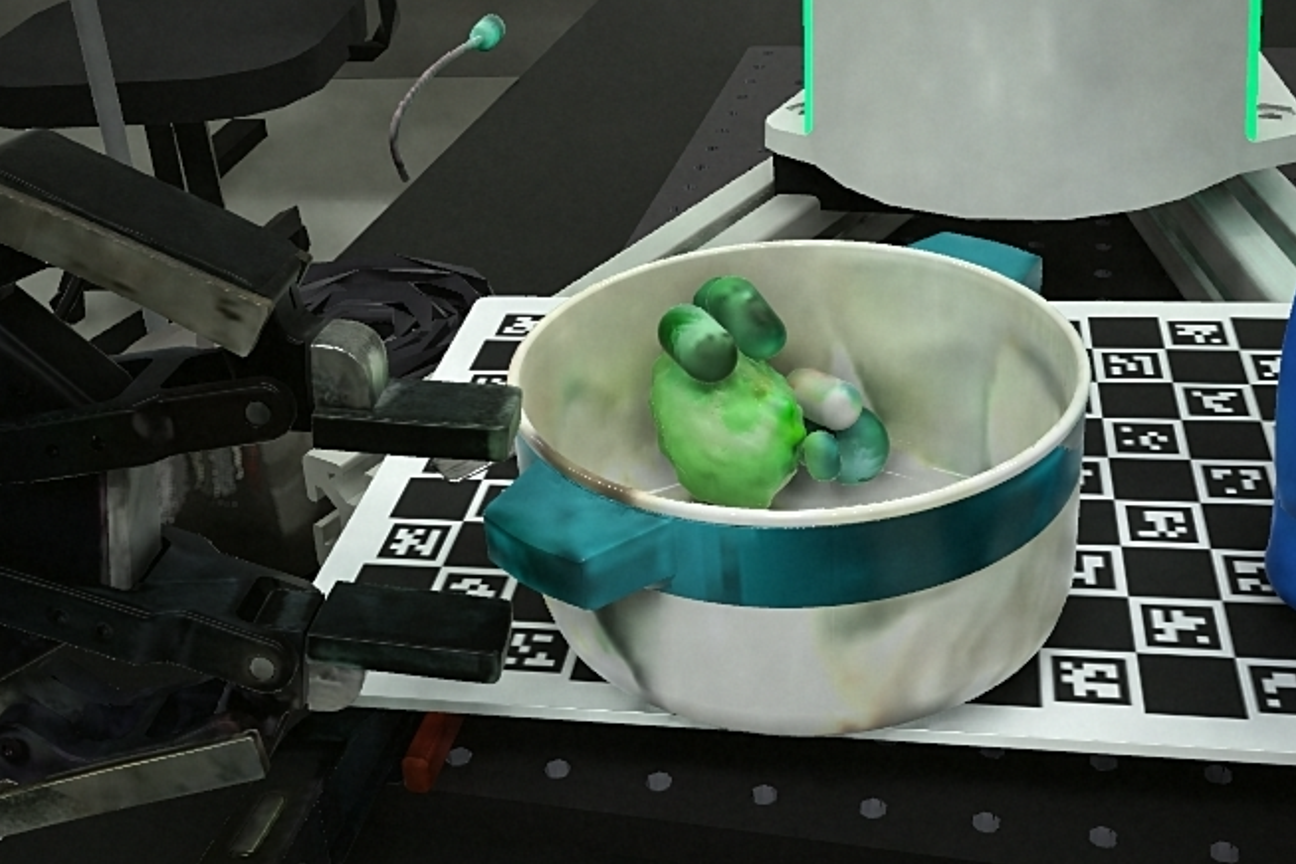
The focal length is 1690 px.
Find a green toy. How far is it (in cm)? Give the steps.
Pixel: (752, 438)
Edges: (685, 305), (772, 498)
Apparent size = √((772 - 685)² + (498 - 305)²) = 212 px
Physical size ≈ 5.2 cm
Depth = focal length · physical size / apparent size = 1690 · 5.2 / 212 = 41.5 cm
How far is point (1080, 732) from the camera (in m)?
0.34
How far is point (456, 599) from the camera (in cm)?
33.8
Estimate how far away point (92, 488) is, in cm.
31.6
